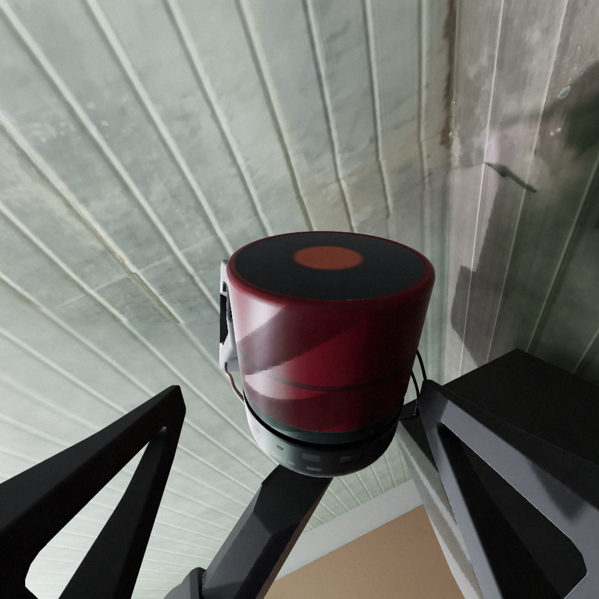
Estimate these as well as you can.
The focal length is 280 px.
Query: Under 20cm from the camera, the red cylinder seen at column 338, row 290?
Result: Yes
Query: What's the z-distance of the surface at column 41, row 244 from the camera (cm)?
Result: 32.6
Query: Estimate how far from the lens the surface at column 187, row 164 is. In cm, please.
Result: 32.5
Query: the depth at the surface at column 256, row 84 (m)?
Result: 0.301
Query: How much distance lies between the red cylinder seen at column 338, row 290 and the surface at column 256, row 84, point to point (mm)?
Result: 333
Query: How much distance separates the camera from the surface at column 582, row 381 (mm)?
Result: 325
